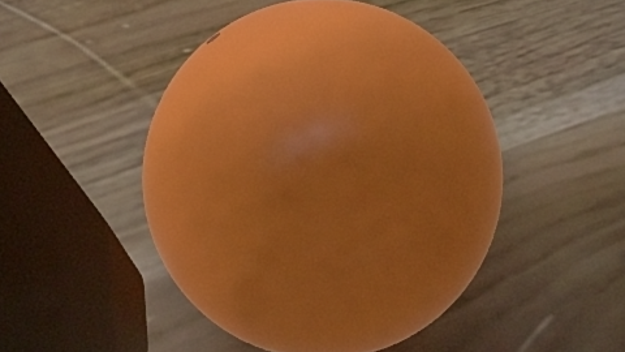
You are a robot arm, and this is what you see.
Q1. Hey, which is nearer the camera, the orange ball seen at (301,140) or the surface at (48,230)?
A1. Comparing the orange ball seen at (301,140) with the surface at (48,230), the nearer to the camera is the surface at (48,230).

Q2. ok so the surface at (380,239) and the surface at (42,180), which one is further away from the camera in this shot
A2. Of the two, the surface at (380,239) and the surface at (42,180), the farther is the surface at (380,239).

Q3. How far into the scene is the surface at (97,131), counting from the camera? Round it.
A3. The estimated depth of the surface at (97,131) from the camera is 20 cm.

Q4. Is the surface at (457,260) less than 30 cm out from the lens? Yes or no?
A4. Yes.

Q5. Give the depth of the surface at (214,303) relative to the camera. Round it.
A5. The range from the camera to the surface at (214,303) is 13 cm.

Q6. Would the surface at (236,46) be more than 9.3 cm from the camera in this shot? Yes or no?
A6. Yes.

